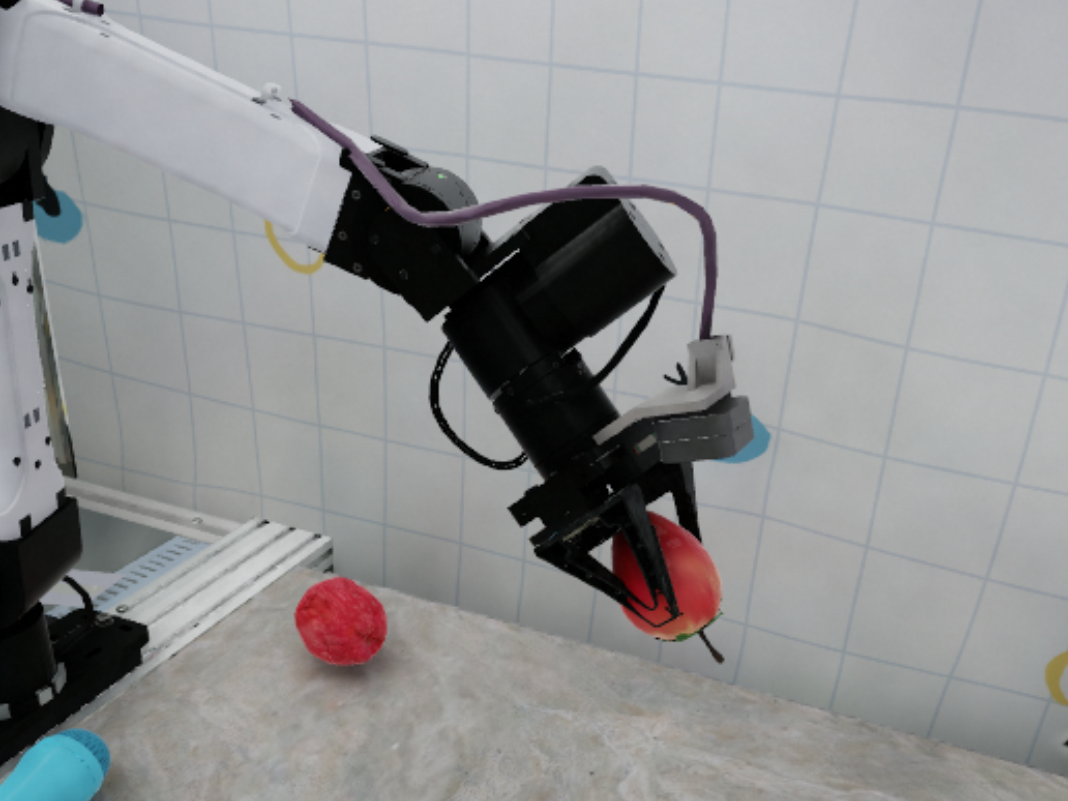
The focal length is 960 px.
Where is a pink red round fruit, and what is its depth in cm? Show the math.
Location: (354, 630)
Edge pixels: (307, 590), (373, 655)
Span in the image = √((373 − 307)² + (655 − 590)²) = 93 px
Actual span ≈ 7.1 cm
Depth = focal length × actual span ÷ span in the image = 960 × 7.1 ÷ 93 = 73.3 cm
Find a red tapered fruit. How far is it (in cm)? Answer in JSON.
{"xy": [702, 578], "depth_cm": 53.2}
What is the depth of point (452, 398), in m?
0.832
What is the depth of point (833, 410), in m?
0.725
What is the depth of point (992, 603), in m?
0.742
